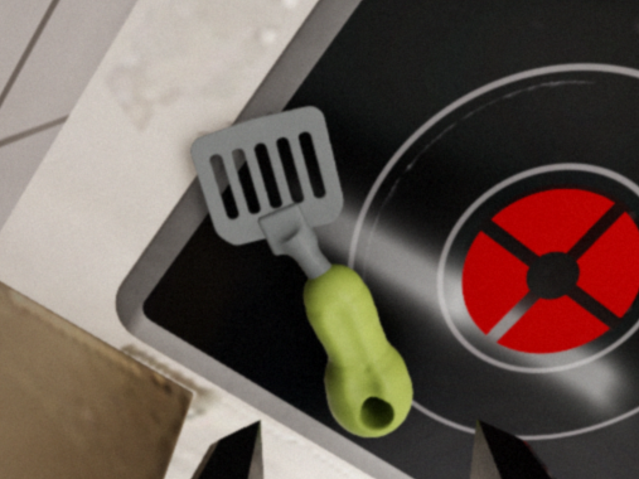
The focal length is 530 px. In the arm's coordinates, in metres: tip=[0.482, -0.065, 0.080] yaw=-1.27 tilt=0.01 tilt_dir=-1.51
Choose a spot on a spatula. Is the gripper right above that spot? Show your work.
Spatula: pixel (381, 373)
Spot straight below the gripper: (359, 382)
Gap right in the picture ≈ 0.005 m
Gap up in the picture ≈ 0.004 m
Picture right, in the arm's axes = (cos(yaw), sin(yaw)) = (cos(-1.27), sin(-1.27)) = (0.296, -0.955)
Picture up, in the arm's axes = (-sin(yaw), cos(yaw)) = (0.955, 0.296)
Move = gap right × picture right + gap up × picture up = 0.005 × (0.296, -0.955) + 0.004 × (0.955, 0.296) = (0.005, -0.004) m
Goal = tip + move = (0.482, -0.065) + (0.005, -0.004) = (0.487, -0.069) m
Length of the move = √(0.005² + (-0.004)²) = 0.006 m
Lined up (within 0.02 m)? 0.006 < 0.02, so yes
